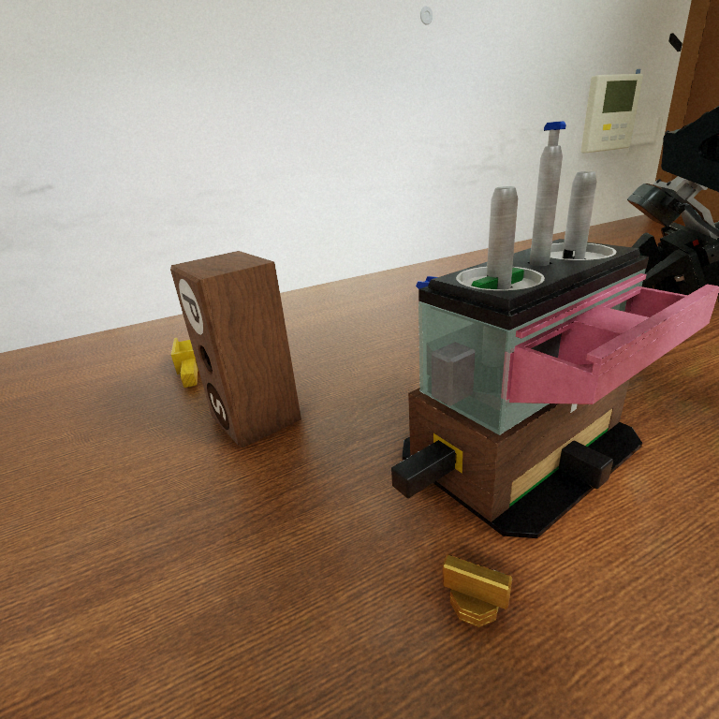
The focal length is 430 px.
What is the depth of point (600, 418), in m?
0.272
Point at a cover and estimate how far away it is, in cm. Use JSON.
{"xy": [259, 393], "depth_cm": 30.2}
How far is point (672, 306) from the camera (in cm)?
19.7
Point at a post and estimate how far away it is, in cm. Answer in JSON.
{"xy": [543, 222], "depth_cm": 21.7}
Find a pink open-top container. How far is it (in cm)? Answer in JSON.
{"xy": [590, 341], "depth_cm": 20.7}
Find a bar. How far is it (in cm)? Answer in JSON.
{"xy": [425, 460], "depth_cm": 22.5}
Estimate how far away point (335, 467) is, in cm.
28.2
